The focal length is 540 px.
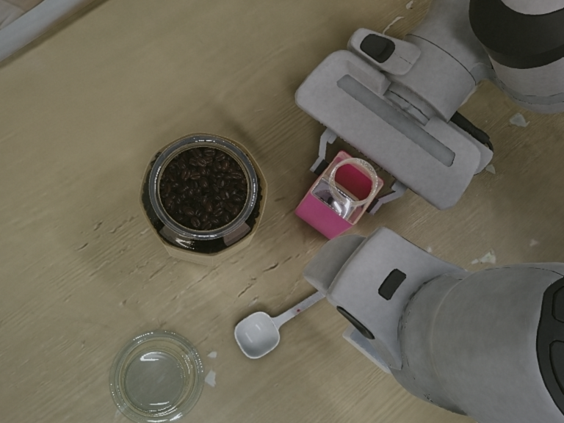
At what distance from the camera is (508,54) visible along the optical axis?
0.421m

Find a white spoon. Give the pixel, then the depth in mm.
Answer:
(248, 333), 593 mm

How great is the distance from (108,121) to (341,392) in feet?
1.313

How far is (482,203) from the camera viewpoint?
26.03 inches

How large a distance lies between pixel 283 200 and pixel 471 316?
385 millimetres

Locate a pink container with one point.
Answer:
(358,178)

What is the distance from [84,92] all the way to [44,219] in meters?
0.151

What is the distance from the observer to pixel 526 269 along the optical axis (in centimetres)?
25.5

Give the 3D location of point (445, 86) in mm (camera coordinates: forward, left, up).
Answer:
(521, -156, 120)

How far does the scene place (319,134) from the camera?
2.132 feet

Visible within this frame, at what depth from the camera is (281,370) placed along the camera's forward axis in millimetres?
592

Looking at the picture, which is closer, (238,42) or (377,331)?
(377,331)

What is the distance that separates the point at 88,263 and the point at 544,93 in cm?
48.0

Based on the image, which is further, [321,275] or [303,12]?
[303,12]

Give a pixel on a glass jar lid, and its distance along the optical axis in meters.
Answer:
(145,371), 0.532 meters

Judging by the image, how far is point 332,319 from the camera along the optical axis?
0.610 meters

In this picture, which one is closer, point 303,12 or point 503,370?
point 503,370

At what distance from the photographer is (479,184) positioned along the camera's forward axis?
26.19 inches

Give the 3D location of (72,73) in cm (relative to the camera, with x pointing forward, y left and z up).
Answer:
(62.4, 24.1, 15.9)

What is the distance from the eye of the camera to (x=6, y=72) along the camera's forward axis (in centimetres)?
61.4
